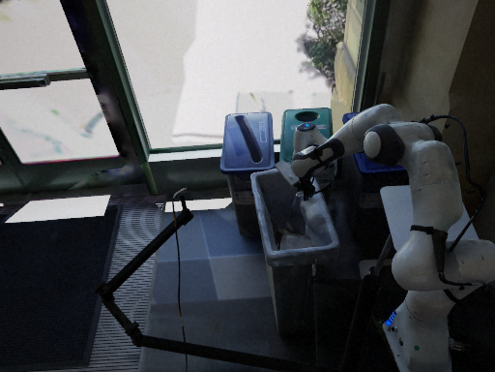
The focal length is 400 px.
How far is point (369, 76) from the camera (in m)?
2.258
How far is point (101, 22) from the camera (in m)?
2.022
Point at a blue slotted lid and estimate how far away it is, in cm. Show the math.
Pixel: (259, 128)
Edges: (222, 144), (273, 141)
Apparent size = √((273 - 222)² + (144 - 141)²) = 51 px
Actual size ≈ 28.4 cm
Distance = focal length × actual size / apparent size = 400 × 28.4 / 51 = 222.7 cm
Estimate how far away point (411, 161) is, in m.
0.981
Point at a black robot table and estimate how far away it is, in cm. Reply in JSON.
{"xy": [357, 311], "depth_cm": 63.4}
